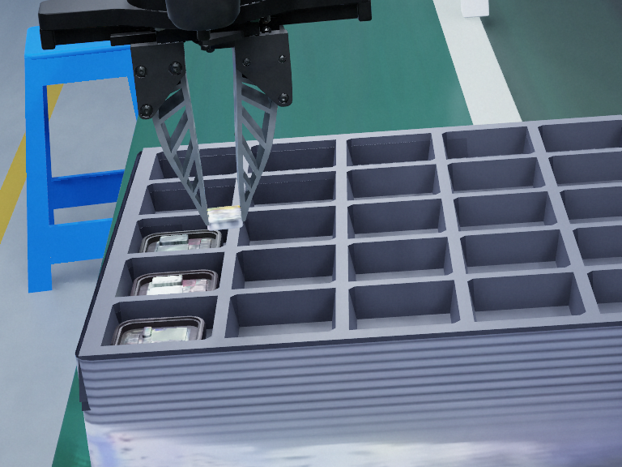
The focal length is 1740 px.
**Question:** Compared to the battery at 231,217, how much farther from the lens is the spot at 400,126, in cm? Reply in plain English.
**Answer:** About 89 centimeters.

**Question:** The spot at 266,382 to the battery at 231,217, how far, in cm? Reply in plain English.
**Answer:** About 8 centimeters.

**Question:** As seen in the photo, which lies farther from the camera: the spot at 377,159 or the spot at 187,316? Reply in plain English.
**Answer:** The spot at 377,159 is further away.

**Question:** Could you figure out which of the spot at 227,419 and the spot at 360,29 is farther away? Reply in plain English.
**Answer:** The spot at 360,29 is the more distant one.

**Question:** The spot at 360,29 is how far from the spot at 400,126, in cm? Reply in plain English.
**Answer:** I'd say 36 centimeters.

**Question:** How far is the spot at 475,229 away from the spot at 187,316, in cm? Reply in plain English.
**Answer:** The distance is about 18 centimeters.

